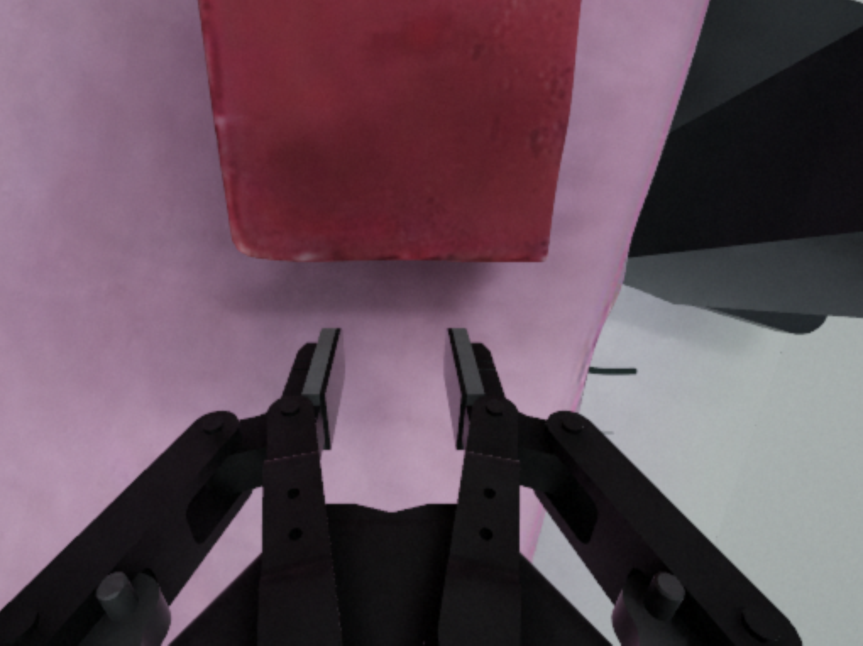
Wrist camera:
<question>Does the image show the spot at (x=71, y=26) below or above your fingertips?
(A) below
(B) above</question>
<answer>(B) above</answer>
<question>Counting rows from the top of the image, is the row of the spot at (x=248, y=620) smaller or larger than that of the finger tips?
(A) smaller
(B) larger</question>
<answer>(B) larger</answer>
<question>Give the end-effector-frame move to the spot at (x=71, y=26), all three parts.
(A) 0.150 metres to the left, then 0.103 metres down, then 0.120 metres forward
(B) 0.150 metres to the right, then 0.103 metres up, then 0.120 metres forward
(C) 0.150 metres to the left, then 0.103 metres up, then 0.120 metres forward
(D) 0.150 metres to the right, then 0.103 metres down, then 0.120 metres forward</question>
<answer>(C) 0.150 metres to the left, then 0.103 metres up, then 0.120 metres forward</answer>
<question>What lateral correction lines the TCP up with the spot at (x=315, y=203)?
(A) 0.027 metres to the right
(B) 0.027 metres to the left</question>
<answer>(B) 0.027 metres to the left</answer>
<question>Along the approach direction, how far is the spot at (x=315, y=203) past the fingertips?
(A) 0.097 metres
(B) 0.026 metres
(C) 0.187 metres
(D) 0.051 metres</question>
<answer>(B) 0.026 metres</answer>
